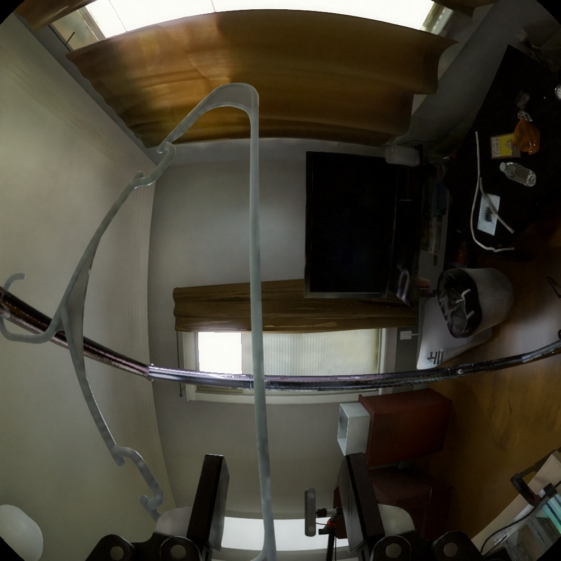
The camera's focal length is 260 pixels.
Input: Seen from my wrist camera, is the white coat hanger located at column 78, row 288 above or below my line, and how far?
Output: 5.1 centimeters up.
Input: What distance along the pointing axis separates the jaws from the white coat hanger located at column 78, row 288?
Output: ~6.7 centimeters.
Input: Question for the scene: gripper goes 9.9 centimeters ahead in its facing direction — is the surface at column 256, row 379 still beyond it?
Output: No.
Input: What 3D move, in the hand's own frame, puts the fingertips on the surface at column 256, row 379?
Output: 1.3 centimeters left; 1.3 centimeters up; 4.2 centimeters forward.
